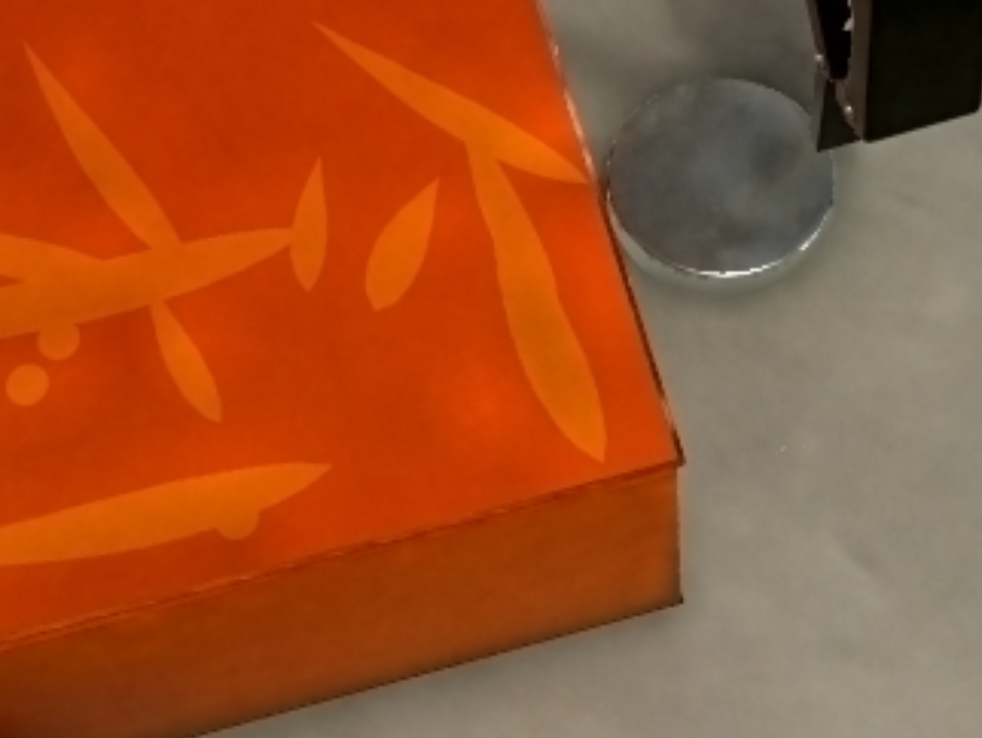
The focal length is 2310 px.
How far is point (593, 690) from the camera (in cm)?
58.6
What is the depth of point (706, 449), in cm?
61.7
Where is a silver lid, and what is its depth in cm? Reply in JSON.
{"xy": [718, 214], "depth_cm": 63.7}
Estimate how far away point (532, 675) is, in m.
0.589
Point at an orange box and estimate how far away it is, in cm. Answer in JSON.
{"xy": [123, 483], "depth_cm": 51.3}
